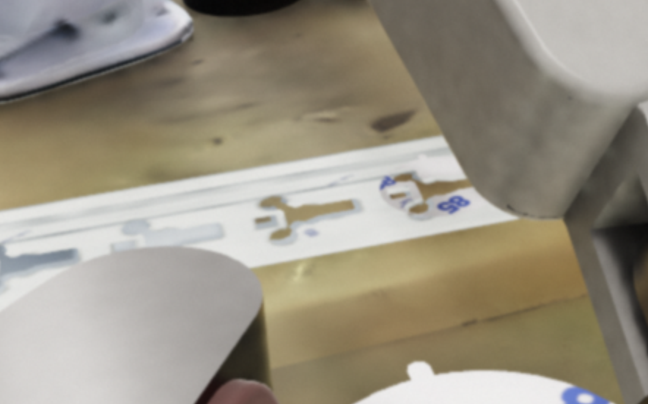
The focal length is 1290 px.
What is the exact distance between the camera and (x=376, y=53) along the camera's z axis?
0.547 m

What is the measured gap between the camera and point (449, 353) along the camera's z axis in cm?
36.0

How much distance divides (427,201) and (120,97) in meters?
0.160

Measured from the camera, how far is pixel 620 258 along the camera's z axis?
0.206 m

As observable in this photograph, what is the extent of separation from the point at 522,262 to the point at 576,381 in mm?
61

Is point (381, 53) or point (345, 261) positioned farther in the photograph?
point (381, 53)

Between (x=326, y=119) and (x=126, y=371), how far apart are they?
39.7 centimetres

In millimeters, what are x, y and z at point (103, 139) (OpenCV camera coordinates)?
(-84, -24, 498)

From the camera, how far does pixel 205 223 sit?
0.431m

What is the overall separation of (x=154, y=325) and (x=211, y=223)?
32.3 centimetres

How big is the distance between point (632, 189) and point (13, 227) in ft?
0.940

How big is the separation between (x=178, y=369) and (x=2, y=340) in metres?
0.016

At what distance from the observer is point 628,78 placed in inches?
7.29

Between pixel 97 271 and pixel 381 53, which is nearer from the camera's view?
pixel 97 271

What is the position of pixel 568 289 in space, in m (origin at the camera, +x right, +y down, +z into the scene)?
(0.073, 0.026, 0.382)

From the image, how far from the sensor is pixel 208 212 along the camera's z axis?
1.432ft

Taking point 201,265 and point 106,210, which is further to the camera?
point 106,210

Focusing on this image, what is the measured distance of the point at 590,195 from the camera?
20.5 centimetres

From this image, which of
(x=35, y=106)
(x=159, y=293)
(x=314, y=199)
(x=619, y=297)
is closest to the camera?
(x=159, y=293)

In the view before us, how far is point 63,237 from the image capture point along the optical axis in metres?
0.431

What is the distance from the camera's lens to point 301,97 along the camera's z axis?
51.6 cm

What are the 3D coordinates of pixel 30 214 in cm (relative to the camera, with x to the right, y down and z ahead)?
(-10.0, 0.4, 44.7)

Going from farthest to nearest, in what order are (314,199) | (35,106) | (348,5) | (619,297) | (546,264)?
(348,5) → (35,106) → (314,199) → (546,264) → (619,297)
